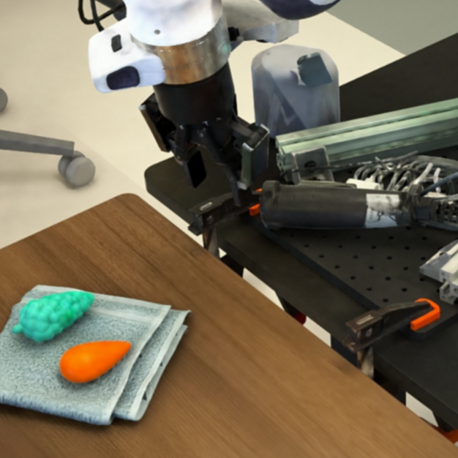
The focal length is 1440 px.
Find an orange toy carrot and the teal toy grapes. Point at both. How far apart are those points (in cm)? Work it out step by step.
Orange toy carrot: at (75, 368), depth ≈ 136.2 cm
Teal toy grapes: at (37, 317), depth ≈ 140.8 cm
Gap in the image plane ≈ 6.4 cm
Depth gap = 140.8 - 136.2 = 4.6 cm
Straight-line distance = √(gap in the image plane² + depth gap²) = √(6.4² + 4.6²) = 7.9 cm
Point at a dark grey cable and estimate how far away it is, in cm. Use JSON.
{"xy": [388, 160], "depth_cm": 161.9}
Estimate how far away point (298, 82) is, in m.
1.639
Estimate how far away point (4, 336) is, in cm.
143.8
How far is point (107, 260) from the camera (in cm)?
156.2
